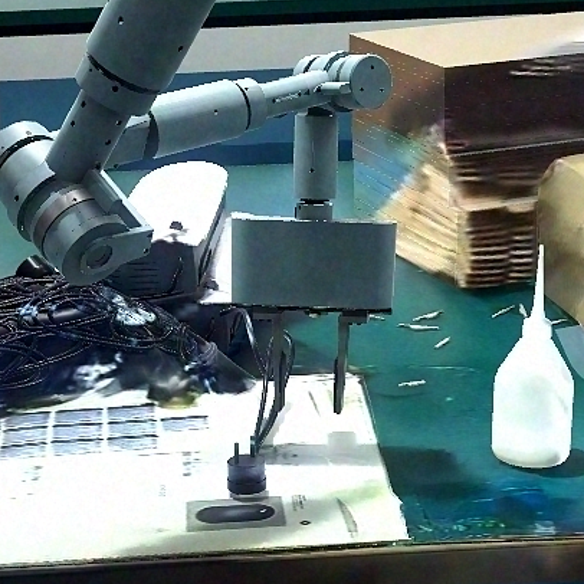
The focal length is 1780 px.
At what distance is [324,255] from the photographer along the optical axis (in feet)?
5.566

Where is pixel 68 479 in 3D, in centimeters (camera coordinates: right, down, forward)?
(-21.4, 17.9, 170.0)

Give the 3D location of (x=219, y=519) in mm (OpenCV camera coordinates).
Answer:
(-65, 205, 1603)

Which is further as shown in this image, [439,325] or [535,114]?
[535,114]

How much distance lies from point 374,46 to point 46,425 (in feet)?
2.654

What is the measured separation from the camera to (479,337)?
6.792 ft

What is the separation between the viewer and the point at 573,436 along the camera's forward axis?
177.6cm

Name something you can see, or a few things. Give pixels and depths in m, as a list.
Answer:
- white squeeze bottle (524, 419): 1.685 m

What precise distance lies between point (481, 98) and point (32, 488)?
84.1 cm

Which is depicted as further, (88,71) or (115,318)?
(115,318)

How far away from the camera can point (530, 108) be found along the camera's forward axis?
2253 millimetres

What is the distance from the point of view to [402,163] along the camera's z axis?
235.5 centimetres

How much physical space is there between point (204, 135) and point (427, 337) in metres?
0.594

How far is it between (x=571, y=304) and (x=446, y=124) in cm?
28.7

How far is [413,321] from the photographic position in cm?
212.9

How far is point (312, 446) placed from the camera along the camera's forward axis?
69.42 inches

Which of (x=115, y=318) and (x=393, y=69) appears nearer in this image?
(x=115, y=318)

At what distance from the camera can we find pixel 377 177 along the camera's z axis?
95.72 inches
